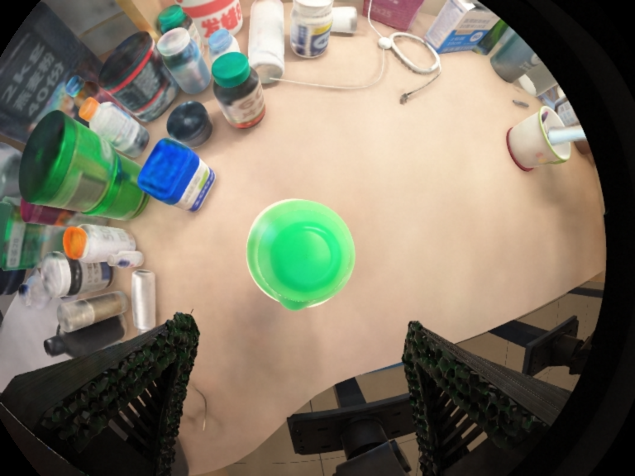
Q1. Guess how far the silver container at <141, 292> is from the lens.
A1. It's roughly 261mm from the lens.

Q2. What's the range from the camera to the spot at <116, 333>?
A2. 255mm.

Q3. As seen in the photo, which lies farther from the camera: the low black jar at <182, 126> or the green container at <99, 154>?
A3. That's the low black jar.

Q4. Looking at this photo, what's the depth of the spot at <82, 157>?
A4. About 152mm.

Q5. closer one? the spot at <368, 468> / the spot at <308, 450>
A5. The spot at <368, 468> is closer.

